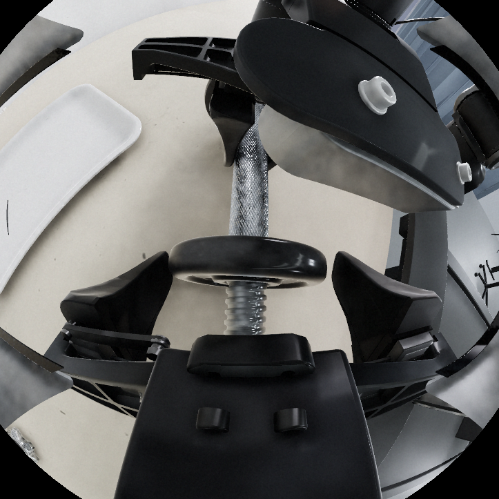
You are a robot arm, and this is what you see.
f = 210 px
<question>To point the jaws dead-on at the white tray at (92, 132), how much should they move horizontally and vertically in the gripper frame?
[1] right by 18.3 centimetres, then up by 10.5 centimetres
[2] left by 18.3 centimetres, then down by 10.5 centimetres
[3] right by 18.3 centimetres, then down by 10.5 centimetres
[4] left by 18.3 centimetres, then up by 10.5 centimetres</question>
<answer>4</answer>
<question>how far the spot at (37, 205) from gripper fingers
[1] 35.0 centimetres
[2] 22.6 centimetres</question>
<answer>2</answer>
<question>Would the hand remain short of the white tray following a 6 centimetres forward move along its axis?
[1] No
[2] Yes</question>
<answer>2</answer>
<question>The spot at (34, 198) within 40 centimetres of the fingers' ends?
[1] Yes
[2] No</question>
<answer>1</answer>
<question>How far do I shift left or right to line up with the spot at (74, 210)?
[1] right by 16.8 centimetres
[2] left by 16.8 centimetres</question>
<answer>2</answer>
<question>Need the vertical delta between the gripper's pointing axis and the spot at (74, 210) in end-effector coordinates.
[1] down by 2.8 centimetres
[2] up by 2.8 centimetres</question>
<answer>2</answer>
<question>remaining fingertip advance to the spot at (74, 210)?
[1] 3.8 centimetres
[2] 1.7 centimetres
[3] 8.2 centimetres
[4] 0.8 centimetres</question>
<answer>1</answer>
